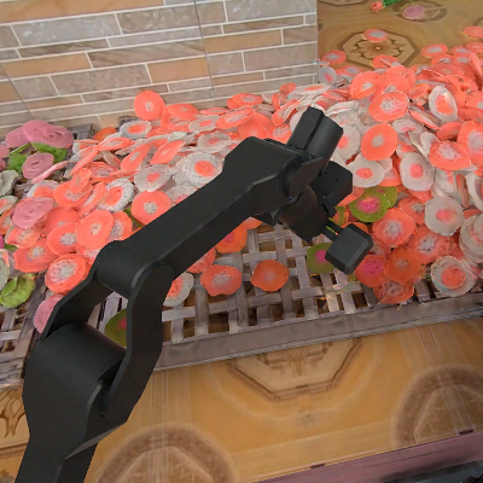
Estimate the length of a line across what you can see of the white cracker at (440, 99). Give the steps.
True span ≈ 6.9 cm
Opposite edges: (436, 87), (448, 121)
Apparent span = √((448 − 436)² + (121 − 87)²) = 36 px
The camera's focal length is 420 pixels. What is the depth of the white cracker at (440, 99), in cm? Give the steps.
Distance from the camera = focal length × true span ÷ apparent span = 420 × 6.9 ÷ 36 = 80.5 cm
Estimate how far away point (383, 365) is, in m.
0.615
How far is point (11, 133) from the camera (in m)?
0.927
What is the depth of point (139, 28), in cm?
84.1
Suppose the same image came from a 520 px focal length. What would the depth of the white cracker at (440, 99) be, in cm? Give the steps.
Distance from the camera = focal length × true span ÷ apparent span = 520 × 6.9 ÷ 36 = 99.7 cm
